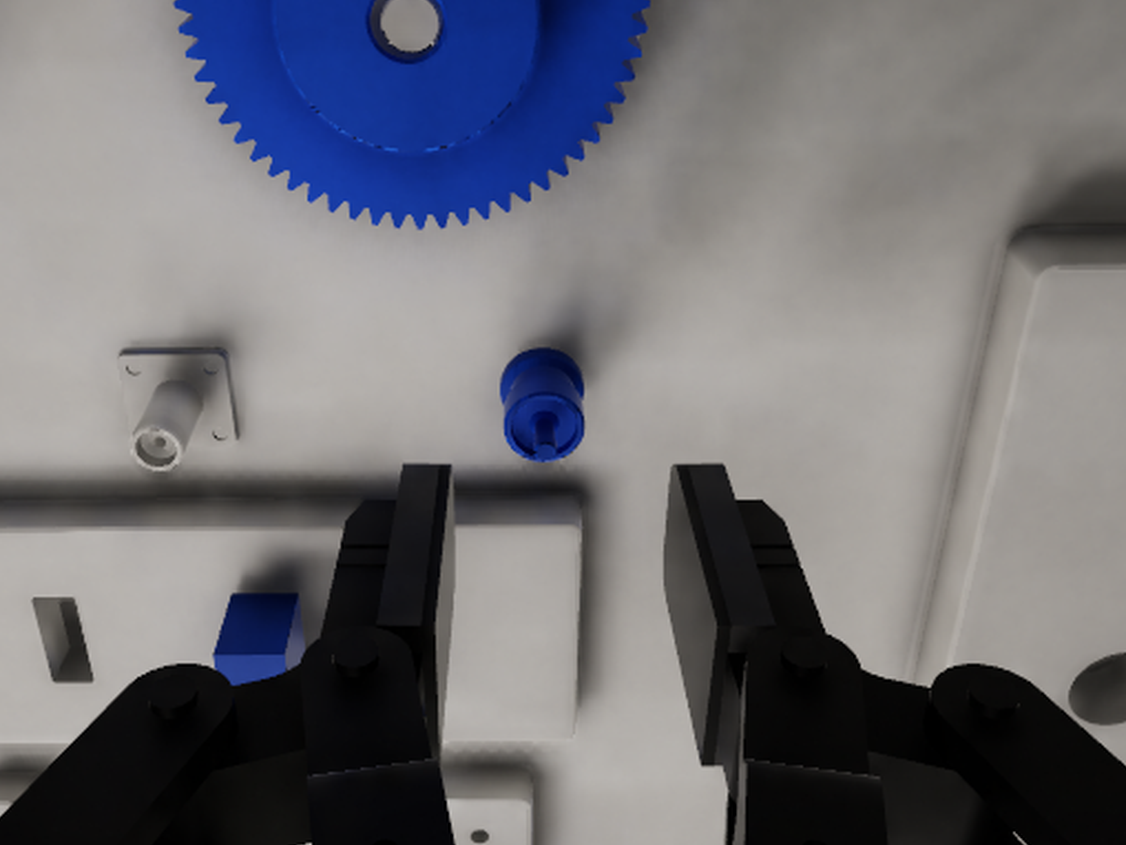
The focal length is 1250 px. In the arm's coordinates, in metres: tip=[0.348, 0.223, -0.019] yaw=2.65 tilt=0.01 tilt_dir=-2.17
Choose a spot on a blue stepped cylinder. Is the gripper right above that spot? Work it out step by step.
Blue stepped cylinder: at (538, 412)
Spot straight below the gripper: (555, 441)
Gap right in the image ≈ -0.003 m
Gap up in the image ≈ 0.005 m
Image right, in the arm's axes = (cos(yaw), sin(yaw)) = (cos(2.65), sin(2.65)) = (-0.882, 0.472)
Image up, in the arm's axes = (-sin(yaw), cos(yaw)) = (-0.472, -0.882)
Move = gap right × image right + gap up × image up = -0.003 × (-0.882, 0.472) + 0.005 × (-0.472, -0.882) = (0.000, -0.006) m
New position = tip + move = (0.348, 0.223) + (0.000, -0.006) = (0.348, 0.217) m
Length of the move = √(0.000² + (-0.006)²) = 0.006 m
Lined up (within 0.02 m)? 0.006 < 0.02, so yes
